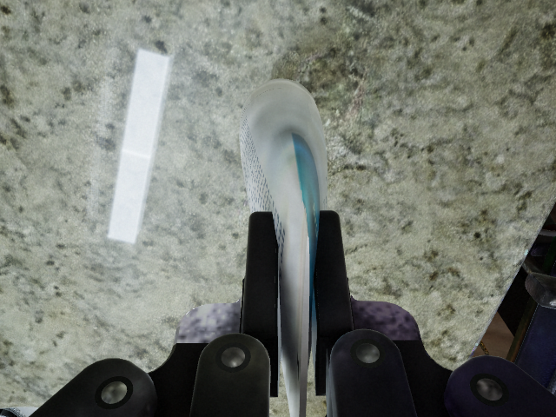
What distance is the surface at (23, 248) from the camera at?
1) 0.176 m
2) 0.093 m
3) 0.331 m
3)

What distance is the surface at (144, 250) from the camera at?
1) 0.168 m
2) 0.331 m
2)

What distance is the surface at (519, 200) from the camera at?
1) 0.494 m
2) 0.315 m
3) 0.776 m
2)

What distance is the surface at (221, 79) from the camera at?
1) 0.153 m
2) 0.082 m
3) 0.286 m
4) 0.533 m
3)

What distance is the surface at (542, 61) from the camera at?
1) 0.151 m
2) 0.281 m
2)

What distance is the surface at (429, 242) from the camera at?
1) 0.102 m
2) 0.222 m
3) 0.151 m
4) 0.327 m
4)

